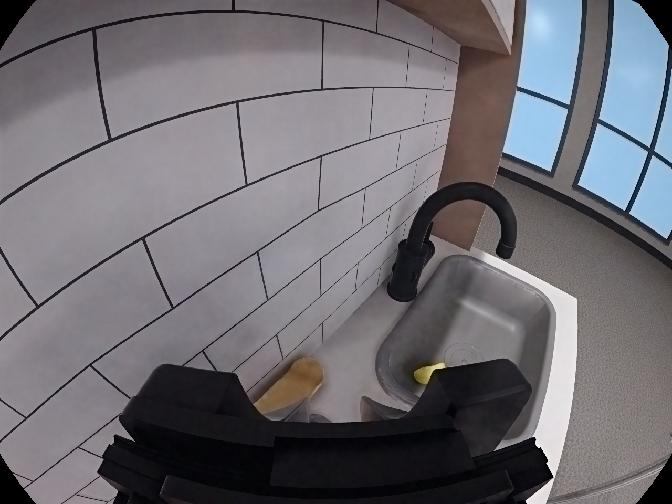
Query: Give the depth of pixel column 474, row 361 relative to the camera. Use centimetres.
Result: 30.2 centimetres
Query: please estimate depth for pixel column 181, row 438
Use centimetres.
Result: 3.1 centimetres
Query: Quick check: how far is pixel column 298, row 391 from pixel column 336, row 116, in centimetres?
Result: 19.6 centimetres
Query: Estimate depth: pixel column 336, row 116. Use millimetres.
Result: 137 millimetres
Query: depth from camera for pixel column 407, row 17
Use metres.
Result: 0.140 metres
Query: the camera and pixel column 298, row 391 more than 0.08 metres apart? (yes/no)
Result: yes
